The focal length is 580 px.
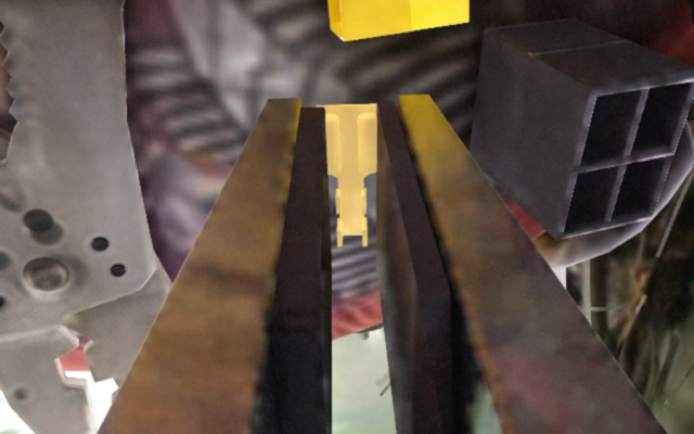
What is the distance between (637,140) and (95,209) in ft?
0.322

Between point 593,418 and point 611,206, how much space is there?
0.082 meters

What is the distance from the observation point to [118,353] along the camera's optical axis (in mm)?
130

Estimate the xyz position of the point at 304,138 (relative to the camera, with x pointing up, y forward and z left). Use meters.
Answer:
(0.008, 0.061, 0.005)

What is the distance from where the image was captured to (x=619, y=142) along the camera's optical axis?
3.73 inches

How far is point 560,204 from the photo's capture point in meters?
0.097

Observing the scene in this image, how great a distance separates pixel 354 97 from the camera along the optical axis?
11.2 cm

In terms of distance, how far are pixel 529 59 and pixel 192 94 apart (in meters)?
0.062

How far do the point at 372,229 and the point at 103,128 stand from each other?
2.37 inches

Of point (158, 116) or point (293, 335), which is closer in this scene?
point (293, 335)

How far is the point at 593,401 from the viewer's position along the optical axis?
2.8cm

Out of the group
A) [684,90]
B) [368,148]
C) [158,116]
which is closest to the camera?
[368,148]

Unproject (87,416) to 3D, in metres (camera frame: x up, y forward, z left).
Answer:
(-0.047, 0.136, 0.061)

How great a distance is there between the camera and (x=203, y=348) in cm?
3.2

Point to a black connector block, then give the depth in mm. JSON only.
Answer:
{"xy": [583, 111], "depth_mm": 87}

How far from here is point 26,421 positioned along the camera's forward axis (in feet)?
0.431

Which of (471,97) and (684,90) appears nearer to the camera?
(684,90)

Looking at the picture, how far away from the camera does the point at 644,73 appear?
89 mm
